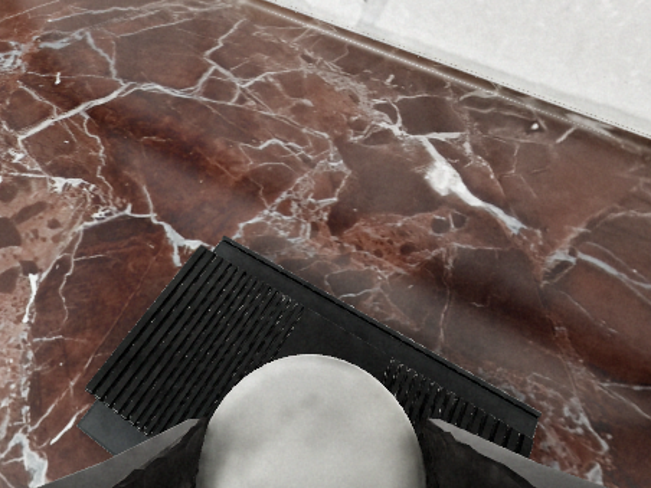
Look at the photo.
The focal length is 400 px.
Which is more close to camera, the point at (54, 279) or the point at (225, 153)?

The point at (54, 279).

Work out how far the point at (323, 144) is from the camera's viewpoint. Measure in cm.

25.7 cm.

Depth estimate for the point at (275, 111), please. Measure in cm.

26.8 cm.

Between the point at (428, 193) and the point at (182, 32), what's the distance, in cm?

22.9 cm.

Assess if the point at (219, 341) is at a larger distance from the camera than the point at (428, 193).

No.

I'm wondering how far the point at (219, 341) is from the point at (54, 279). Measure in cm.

12.5 cm.

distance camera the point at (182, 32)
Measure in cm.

30.1 cm.

